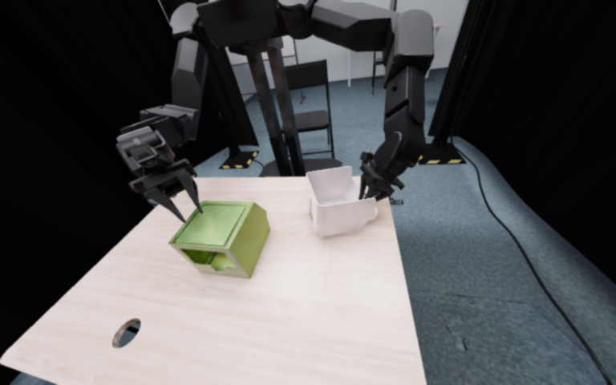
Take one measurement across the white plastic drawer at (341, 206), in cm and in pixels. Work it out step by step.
Real size ≈ 17.1 cm
Endpoints: (335, 167), (346, 232)
Size in pixels = √((346 - 335)² + (232 - 167)²) = 66 px
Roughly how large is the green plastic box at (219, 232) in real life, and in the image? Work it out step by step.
Real size ≈ 17.0 cm
Endpoints: (214, 274), (223, 201)
Size in pixels = √((223 - 214)² + (274 - 201)²) = 74 px
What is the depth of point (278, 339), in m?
0.336
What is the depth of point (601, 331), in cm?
71.7
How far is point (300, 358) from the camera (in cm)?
31.2
